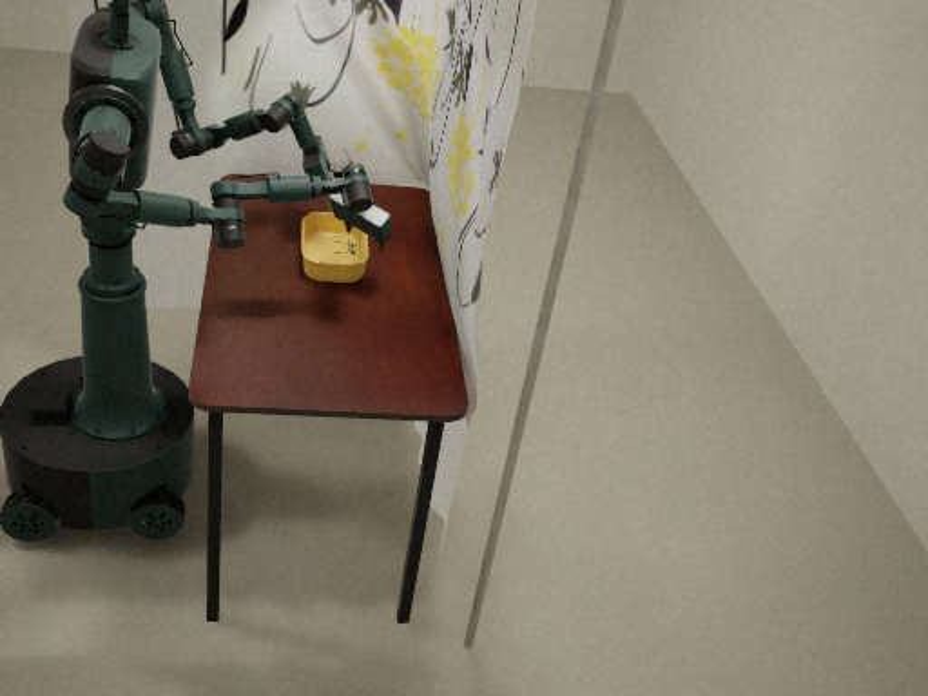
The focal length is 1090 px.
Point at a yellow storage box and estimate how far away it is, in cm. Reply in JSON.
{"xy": [327, 232], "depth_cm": 286.0}
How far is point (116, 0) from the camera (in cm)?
222.2
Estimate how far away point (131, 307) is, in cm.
265.1
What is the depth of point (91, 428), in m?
2.817
